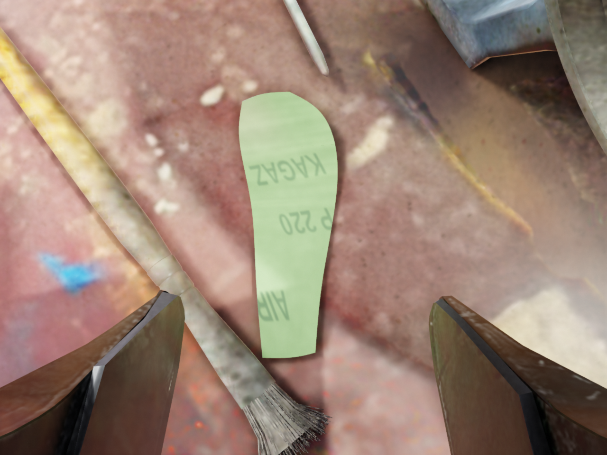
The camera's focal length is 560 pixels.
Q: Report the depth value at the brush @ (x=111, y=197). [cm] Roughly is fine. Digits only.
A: 19
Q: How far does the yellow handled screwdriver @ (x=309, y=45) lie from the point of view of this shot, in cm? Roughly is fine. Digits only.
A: 20
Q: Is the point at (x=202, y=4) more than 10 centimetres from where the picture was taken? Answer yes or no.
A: Yes.
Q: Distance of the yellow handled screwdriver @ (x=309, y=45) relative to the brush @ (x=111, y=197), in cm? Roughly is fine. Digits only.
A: 9
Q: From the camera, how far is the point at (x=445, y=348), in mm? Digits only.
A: 135
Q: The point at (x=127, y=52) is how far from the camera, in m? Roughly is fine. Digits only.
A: 0.21
